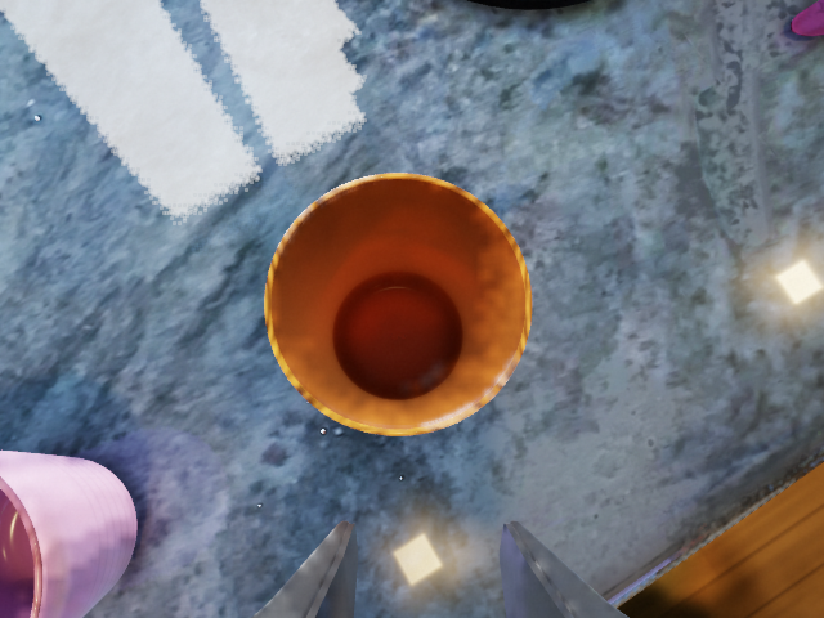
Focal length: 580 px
Relative to my fingers, the orange cup at (388, 348) is on my left.
With the gripper as reference, pixel (649, 317) sits to the right.
Between pixel (715, 7) and pixel (789, 398), the end effector is closest to pixel (789, 398).
Along where the gripper points, the separation between its tips and the orange cup at (388, 348) is 12.3 centimetres.
The approach depth from the fingertips to pixel (649, 317) is about 13.8 centimetres.
